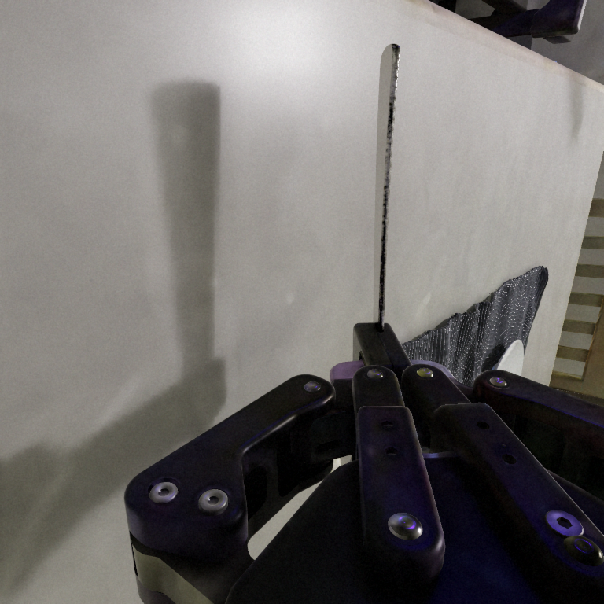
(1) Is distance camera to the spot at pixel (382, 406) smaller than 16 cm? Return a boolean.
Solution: true
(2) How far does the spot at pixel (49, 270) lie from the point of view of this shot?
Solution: about 11 cm
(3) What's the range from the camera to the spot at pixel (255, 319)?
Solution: about 17 cm
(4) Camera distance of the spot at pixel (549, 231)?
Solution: about 56 cm
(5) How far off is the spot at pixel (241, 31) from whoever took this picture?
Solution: about 14 cm
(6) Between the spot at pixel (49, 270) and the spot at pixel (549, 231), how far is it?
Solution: about 59 cm
